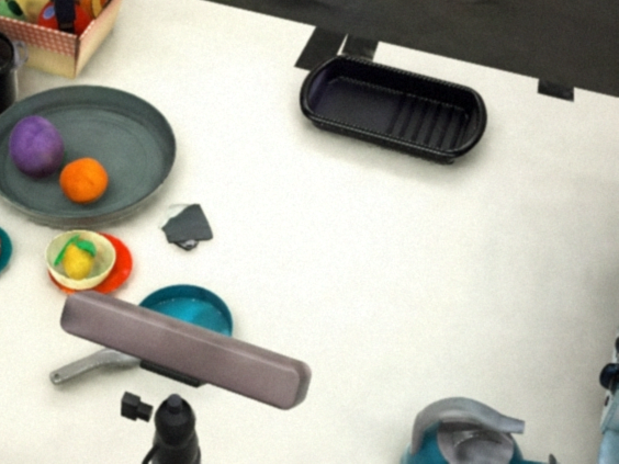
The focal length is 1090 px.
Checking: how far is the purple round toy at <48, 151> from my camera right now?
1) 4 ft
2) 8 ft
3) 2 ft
1
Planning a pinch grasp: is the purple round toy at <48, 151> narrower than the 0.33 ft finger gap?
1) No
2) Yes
2
